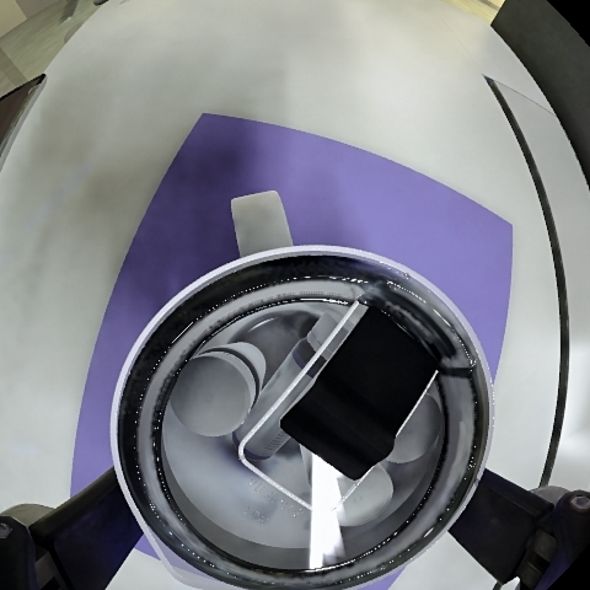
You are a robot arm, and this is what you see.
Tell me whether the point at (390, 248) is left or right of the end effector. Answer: Right.
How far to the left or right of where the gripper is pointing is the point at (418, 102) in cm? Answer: 12.4 cm to the right.
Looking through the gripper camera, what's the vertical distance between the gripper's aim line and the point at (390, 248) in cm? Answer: 10.0 cm up.
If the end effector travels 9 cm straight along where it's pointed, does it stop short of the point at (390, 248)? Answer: No.
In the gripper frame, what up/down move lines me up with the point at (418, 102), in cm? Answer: 24.5 cm up.
